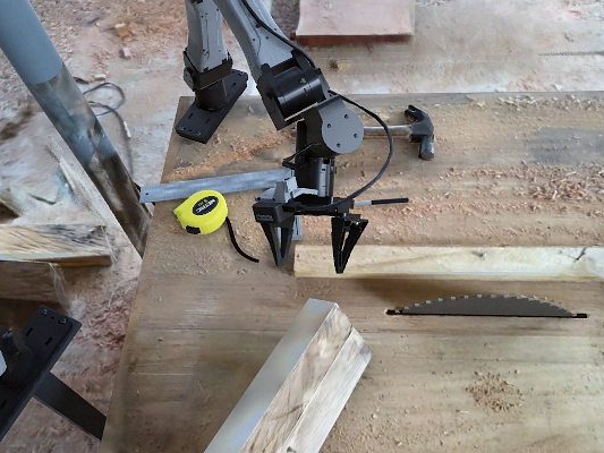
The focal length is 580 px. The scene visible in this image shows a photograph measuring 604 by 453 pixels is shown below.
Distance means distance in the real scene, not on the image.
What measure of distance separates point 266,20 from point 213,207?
1.228 feet

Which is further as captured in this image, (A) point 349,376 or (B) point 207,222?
(B) point 207,222

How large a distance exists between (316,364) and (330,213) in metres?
0.20

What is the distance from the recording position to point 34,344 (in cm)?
92.8

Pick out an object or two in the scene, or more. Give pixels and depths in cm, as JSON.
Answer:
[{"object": "pale mottled wooden board", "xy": [279, 408], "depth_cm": 73.4}, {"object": "yellow tape measure", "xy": [206, 213], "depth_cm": 103.8}]

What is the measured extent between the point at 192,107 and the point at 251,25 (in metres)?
0.45

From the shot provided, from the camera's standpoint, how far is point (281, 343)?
2.607 ft

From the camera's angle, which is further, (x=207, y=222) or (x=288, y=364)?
(x=207, y=222)

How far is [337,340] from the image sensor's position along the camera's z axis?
0.82 meters

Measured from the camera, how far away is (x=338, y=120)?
2.365 ft

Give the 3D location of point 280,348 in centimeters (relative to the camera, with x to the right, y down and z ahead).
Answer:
(-2.9, 16.5, 78.9)

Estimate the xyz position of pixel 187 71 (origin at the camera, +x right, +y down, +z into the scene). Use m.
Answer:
(-0.214, -0.290, 1.089)

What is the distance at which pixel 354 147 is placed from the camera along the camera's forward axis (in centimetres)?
72.8

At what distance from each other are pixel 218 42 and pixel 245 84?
242 millimetres

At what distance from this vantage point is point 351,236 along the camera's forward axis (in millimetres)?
800

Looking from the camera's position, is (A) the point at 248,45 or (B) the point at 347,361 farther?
(B) the point at 347,361

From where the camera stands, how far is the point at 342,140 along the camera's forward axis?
72.3cm

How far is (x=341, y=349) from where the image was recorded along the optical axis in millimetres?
827
